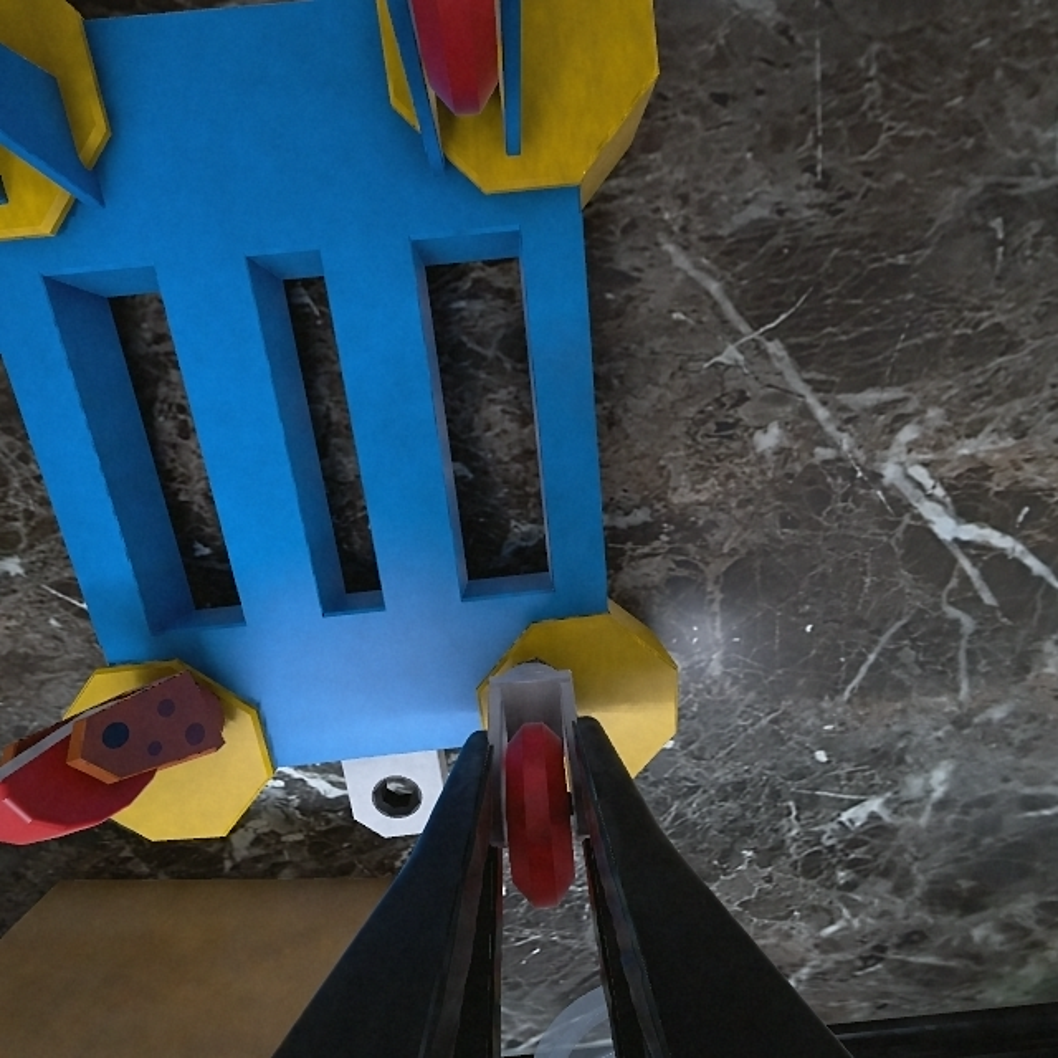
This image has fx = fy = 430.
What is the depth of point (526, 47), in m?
0.085
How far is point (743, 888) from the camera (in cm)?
16.3
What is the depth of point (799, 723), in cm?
14.8
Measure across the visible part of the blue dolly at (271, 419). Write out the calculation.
True span ≈ 13.2 cm
Opposite edges: (23, 419), (594, 419)
Span in the image = 594 - 23 = 571 px
